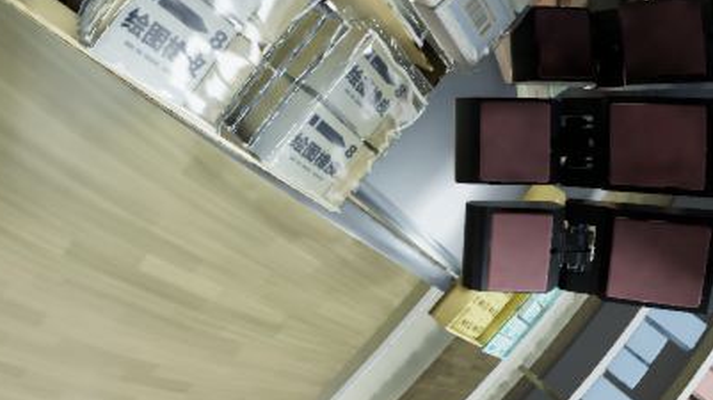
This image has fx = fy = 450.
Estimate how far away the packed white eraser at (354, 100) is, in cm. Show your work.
Real size ≈ 5.5 cm
Edges: (288, 182), (400, 46)
Apparent size = √((400 - 288)² + (182 - 46)²) = 176 px
Distance = focal length × real size / apparent size = 450 × 5.5 / 176 = 14.1 cm
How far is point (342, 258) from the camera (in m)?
1.79
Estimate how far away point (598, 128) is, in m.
0.12
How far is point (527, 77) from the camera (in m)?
0.14
